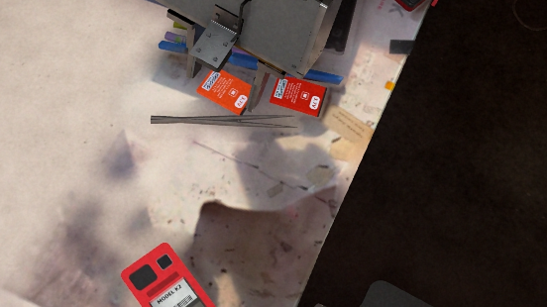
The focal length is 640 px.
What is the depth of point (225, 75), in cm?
64.3
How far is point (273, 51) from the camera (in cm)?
53.0
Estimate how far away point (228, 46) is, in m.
0.528
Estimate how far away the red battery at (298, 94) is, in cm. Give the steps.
Physical span: about 5.2 cm
Edge pixels: (273, 87), (322, 102)
Span in pixels = sqrt((322 - 273)^2 + (102 - 87)^2) = 51 px
Distance = focal length * physical span / span in pixels = 640 * 5.2 / 51 = 65.3 cm
